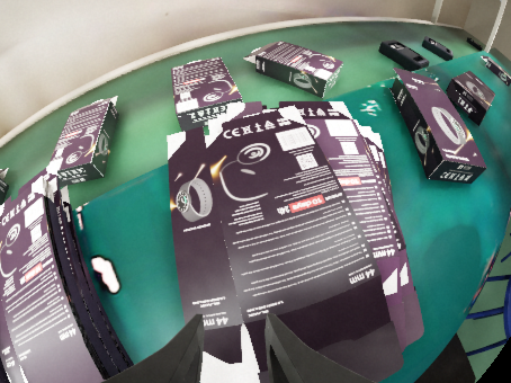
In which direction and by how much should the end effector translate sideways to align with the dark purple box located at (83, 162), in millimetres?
Left 216 mm.
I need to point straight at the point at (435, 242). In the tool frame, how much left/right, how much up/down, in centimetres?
Right 21.7 cm, then down 1.9 cm.
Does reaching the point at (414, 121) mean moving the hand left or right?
Right.
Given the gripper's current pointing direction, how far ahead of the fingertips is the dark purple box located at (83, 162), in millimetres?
Roughly 198 mm.
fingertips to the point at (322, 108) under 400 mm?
Yes.
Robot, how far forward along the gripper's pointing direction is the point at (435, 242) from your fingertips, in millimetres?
Roughly 76 mm.
